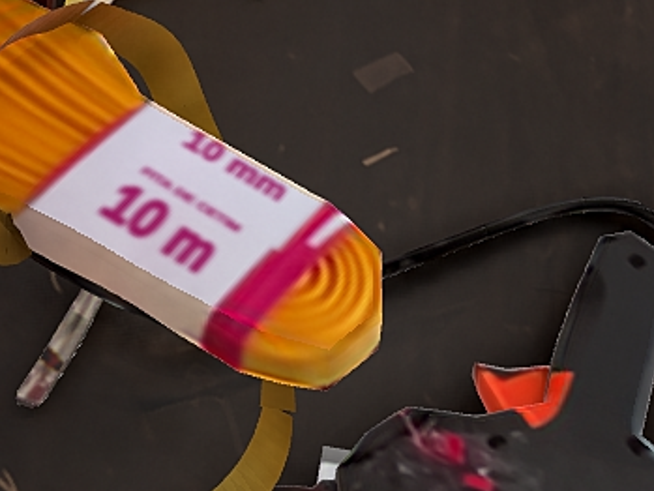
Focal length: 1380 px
1. From the camera's point of view, is the black glue gun at (578, 490) more than 600mm away? Return a boolean.
false
2. From the camera's point of view, is the thin pinkish stick at (45, 379) more than 500mm away? Return a boolean.
false
3. From the camera's point of view, is the spot at (559, 150) more than 200mm away? Return a boolean.
true
4. From the camera's point of view, is the spot at (379, 45) more than 200mm away? Return a boolean.
true
